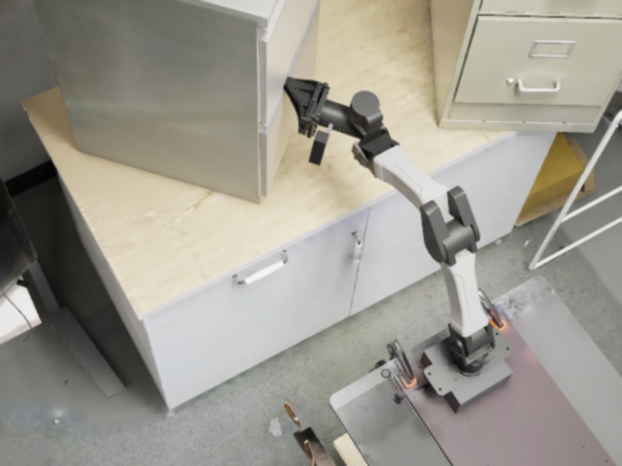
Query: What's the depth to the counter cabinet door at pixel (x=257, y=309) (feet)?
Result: approx. 8.6 ft
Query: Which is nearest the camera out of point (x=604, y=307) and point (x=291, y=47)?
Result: point (x=291, y=47)
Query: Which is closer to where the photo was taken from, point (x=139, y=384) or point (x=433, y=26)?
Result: point (x=433, y=26)
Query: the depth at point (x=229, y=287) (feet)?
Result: approx. 7.9 ft
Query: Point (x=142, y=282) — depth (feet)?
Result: approx. 7.4 ft
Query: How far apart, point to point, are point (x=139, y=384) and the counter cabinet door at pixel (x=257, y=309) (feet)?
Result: approx. 2.1 ft
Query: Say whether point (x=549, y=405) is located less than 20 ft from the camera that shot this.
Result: yes
